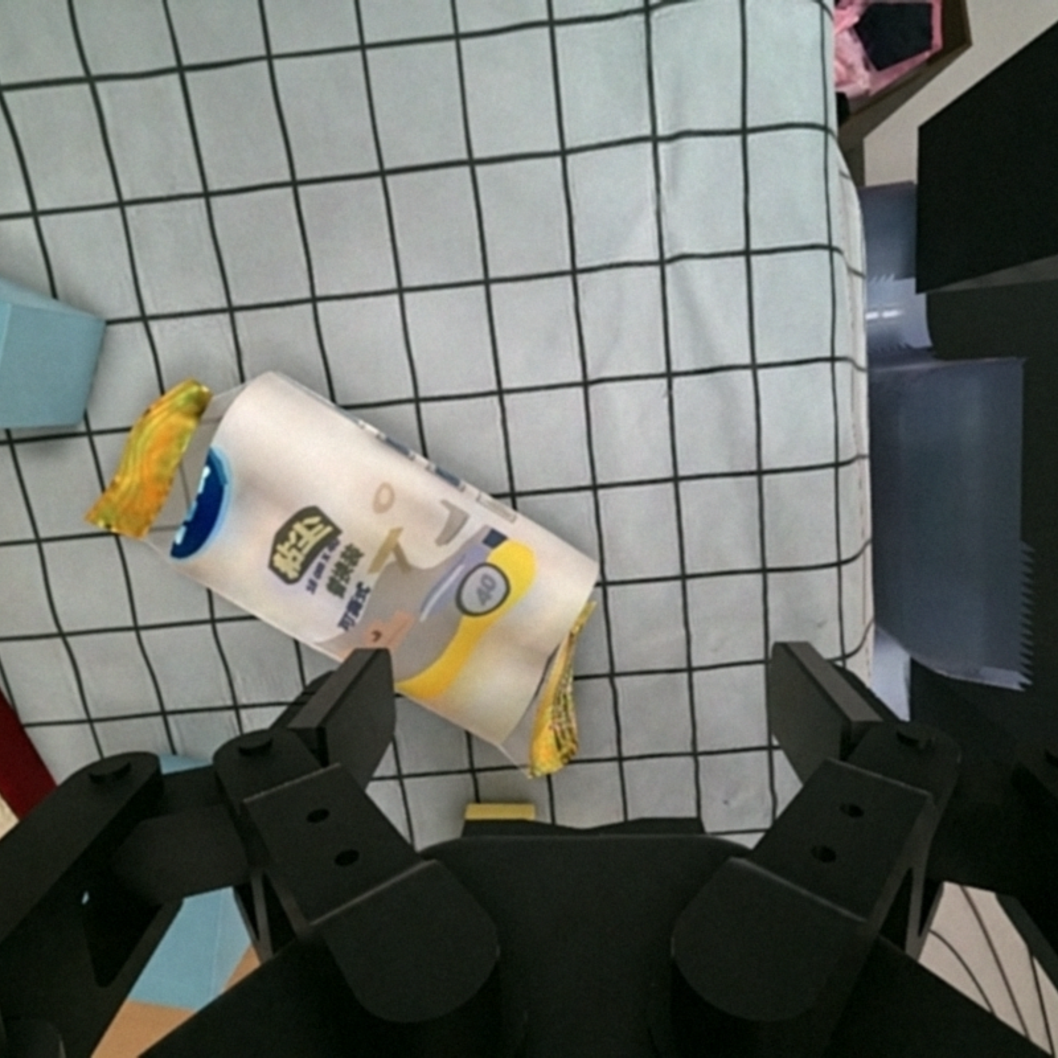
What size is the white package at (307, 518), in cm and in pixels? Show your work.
Real size ≈ 20.7 cm
Opposite edges: (136, 420), (571, 671)
Size in pixels = √((571 - 136)² + (671 - 420)²) = 502 px
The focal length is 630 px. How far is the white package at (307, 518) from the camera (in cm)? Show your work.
Depth = focal length × real size / size in pixels = 630 × 20.7 / 502 = 26.0 cm
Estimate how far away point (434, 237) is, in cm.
26.9
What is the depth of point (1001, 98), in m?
0.446
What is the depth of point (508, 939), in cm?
6.3
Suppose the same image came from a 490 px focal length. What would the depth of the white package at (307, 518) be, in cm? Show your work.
Depth = focal length × real size / size in pixels = 490 × 20.7 / 502 = 20.2 cm
